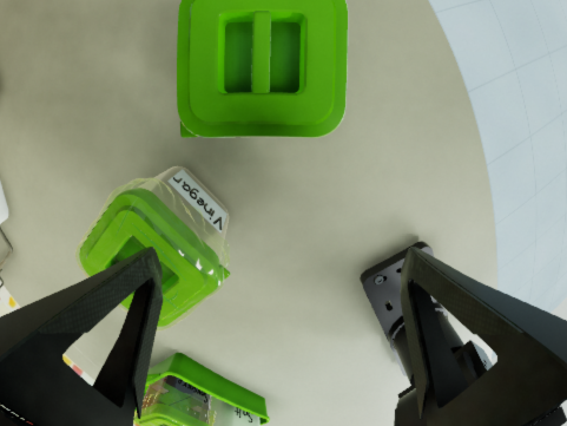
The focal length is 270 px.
The green tray at 182,366 lies at roughly 26 centimeters from the camera.
In camera coordinates, the point at 101,296 has a depth of 6 centimeters.
The camera is separated from the point at 279,78 by 11 centimeters.
